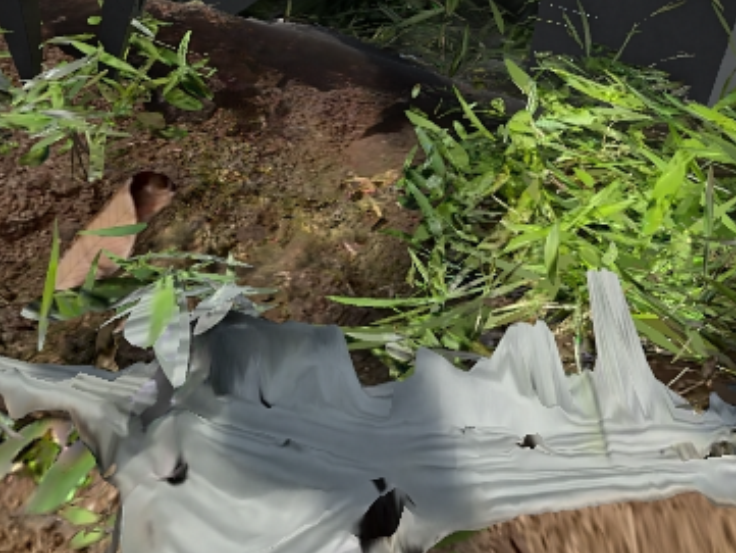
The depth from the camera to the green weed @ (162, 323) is 0.421 metres.
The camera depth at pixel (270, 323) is 0.449 metres.
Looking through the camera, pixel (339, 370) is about 0.445 metres away.
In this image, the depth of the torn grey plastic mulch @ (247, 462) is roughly 0.417 metres.
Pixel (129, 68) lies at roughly 0.405 metres from the camera.
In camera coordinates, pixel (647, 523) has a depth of 0.431 metres.
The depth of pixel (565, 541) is 0.428 metres.
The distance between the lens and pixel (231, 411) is 0.438 metres.
